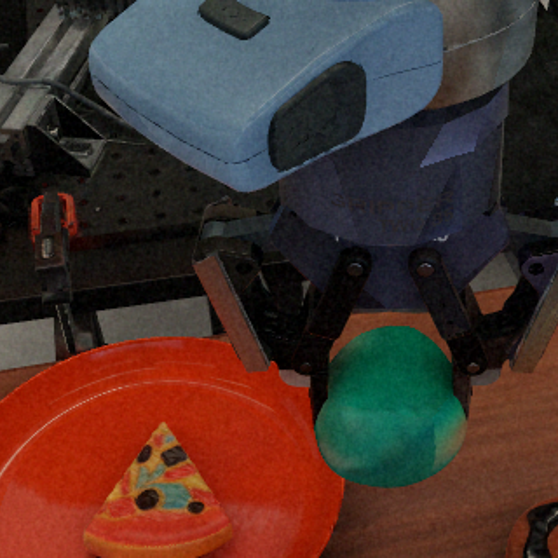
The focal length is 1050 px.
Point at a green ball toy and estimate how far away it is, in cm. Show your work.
Pixel: (405, 442)
Endpoints: (362, 333), (409, 484)
Apparent size = sqrt((409 - 362)**2 + (484 - 333)**2) = 158 px
Actual size ~ 6.4 cm
Depth = focal length * actual size / apparent size = 1050 * 6.4 / 158 = 42.5 cm
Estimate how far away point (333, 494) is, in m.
0.49
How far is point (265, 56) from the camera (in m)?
0.26
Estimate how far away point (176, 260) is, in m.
0.70
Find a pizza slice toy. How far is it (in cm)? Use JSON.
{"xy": [164, 520], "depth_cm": 47.3}
